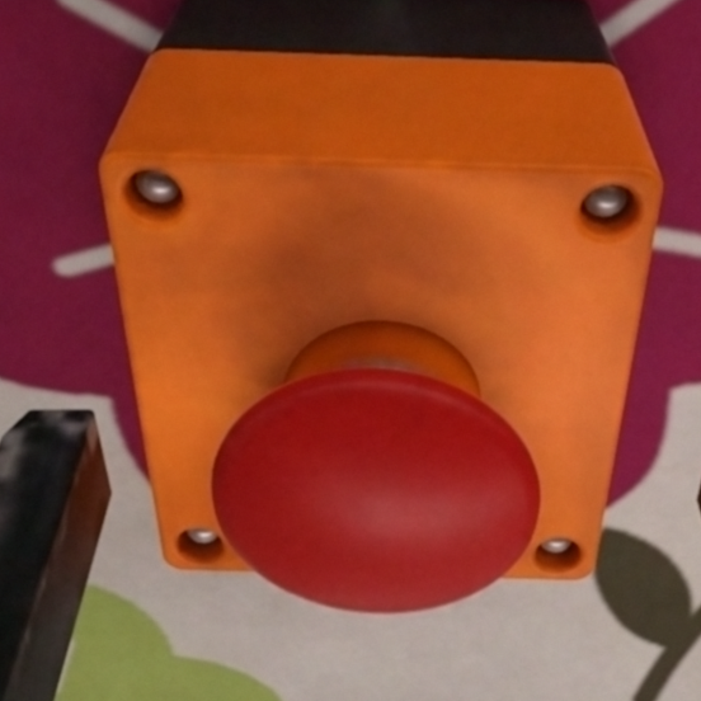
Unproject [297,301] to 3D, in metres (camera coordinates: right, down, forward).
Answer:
(-0.007, -0.007, 0.151)

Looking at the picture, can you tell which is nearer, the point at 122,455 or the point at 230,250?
the point at 230,250

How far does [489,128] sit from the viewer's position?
0.144 m

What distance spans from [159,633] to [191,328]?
0.162m

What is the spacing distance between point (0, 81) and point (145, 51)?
26mm

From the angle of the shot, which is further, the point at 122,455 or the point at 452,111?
the point at 122,455

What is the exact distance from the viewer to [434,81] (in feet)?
0.510

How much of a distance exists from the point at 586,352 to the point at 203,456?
0.196ft

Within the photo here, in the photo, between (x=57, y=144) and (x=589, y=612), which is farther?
(x=589, y=612)

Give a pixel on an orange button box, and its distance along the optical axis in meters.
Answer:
[354, 395], 0.130 meters

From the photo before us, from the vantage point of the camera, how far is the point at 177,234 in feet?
0.475

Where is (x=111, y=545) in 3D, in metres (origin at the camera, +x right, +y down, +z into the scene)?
(-0.058, 0.048, 0.273)

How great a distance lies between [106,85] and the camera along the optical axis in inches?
7.79

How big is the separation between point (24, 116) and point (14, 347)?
0.054m

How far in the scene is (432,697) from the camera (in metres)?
0.307

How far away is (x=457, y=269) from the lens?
146 millimetres

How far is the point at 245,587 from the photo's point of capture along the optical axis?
28.1cm

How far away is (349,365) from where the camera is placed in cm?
14.6
